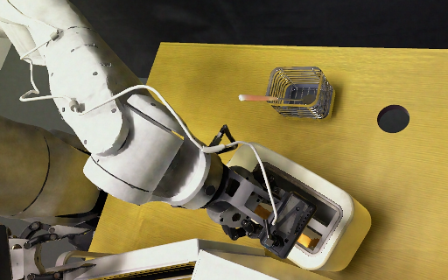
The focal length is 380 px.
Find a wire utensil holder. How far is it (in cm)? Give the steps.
Location: (292, 92)
Edge pixels: (266, 94), (335, 94)
Apparent span = 335 − 266 = 69 px
Physical span ≈ 13.9 cm
Distance from the camera = focal length × physical span / apparent span = 380 × 13.9 / 69 = 76.6 cm
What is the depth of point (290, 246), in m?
0.396
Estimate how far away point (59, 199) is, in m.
0.894
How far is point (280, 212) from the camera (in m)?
0.404
